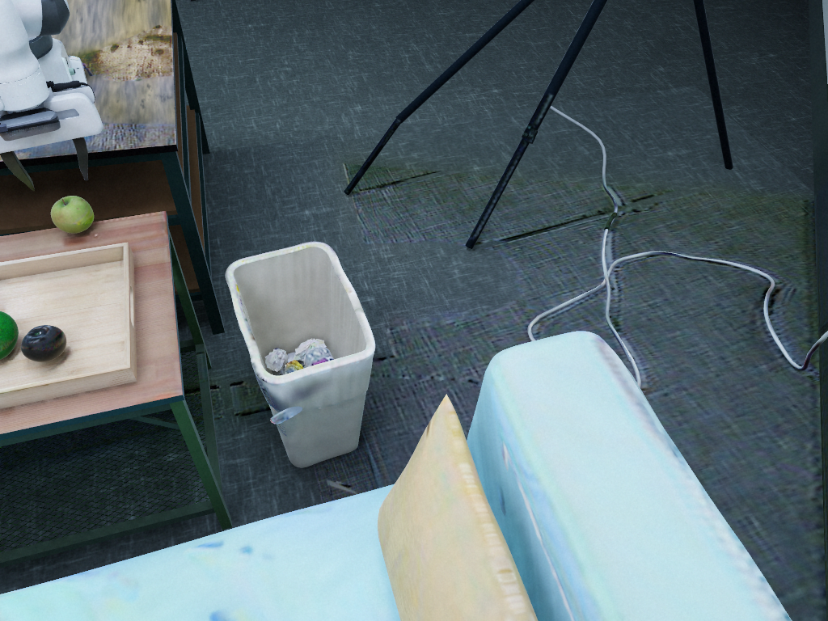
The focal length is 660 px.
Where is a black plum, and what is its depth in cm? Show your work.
Pixel: (49, 349)
Edges: (44, 325), (44, 362)
Span in the image = 362 - 325 = 37 px
Actual span ≈ 5.6 cm
Distance = focal length * actual span / span in the image = 660 * 5.6 / 37 = 99.9 cm
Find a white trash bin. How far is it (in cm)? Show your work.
Pixel: (304, 288)
Edges: (279, 249), (346, 453)
Span in the image = sqrt((346 - 279)^2 + (453 - 249)^2) = 215 px
Actual span ≈ 47.3 cm
Distance = focal length * actual span / span in the image = 660 * 47.3 / 215 = 145.2 cm
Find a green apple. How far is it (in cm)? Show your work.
Pixel: (64, 213)
Edges: (54, 223), (90, 205)
Span in the image = sqrt((90 - 54)^2 + (223 - 205)^2) = 40 px
Actual span ≈ 7.0 cm
Distance = focal length * actual span / span in the image = 660 * 7.0 / 40 = 115.5 cm
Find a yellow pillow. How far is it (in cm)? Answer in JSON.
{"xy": [457, 576], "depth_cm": 64.9}
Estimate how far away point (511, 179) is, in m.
2.197
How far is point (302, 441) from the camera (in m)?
1.352
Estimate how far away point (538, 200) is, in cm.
213.0
